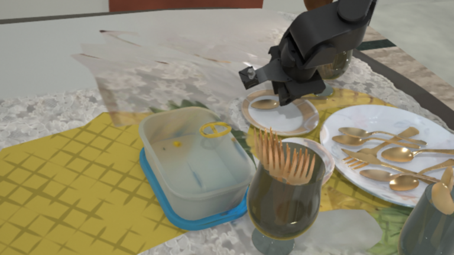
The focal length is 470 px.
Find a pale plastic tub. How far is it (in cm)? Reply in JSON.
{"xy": [200, 137], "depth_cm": 76.3}
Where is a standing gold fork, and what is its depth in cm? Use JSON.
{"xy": [272, 171], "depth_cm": 51.5}
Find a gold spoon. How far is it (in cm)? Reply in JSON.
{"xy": [263, 103], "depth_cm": 87.9}
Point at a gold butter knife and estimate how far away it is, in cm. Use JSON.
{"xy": [367, 160], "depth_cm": 76.5}
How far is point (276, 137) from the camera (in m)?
0.497
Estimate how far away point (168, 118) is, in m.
0.735
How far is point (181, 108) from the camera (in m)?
0.743
